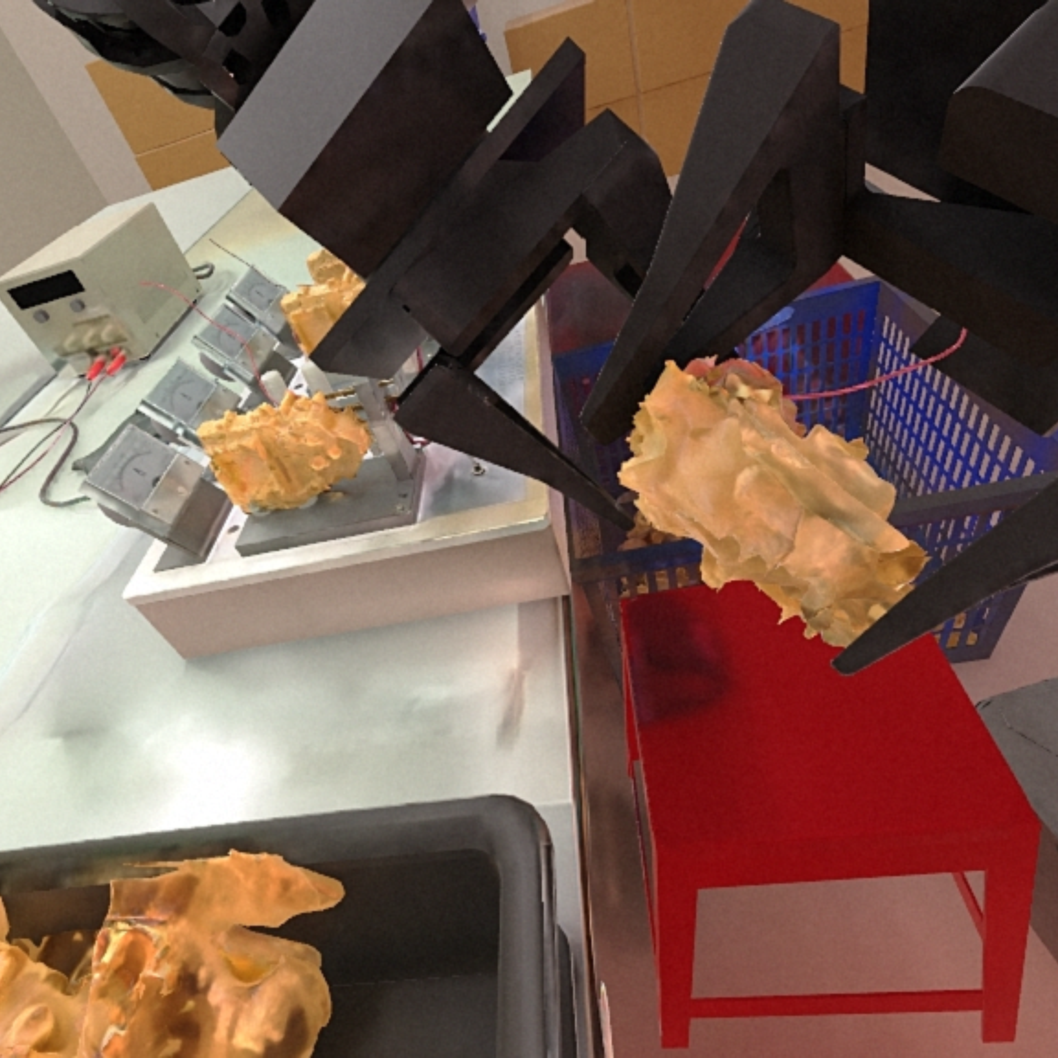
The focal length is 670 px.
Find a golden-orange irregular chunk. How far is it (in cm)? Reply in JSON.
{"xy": [164, 998], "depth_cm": 23.7}
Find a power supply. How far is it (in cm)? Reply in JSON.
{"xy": [72, 307], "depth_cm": 92.5}
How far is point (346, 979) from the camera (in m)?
0.285
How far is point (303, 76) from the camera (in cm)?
10.8
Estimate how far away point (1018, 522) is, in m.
0.096
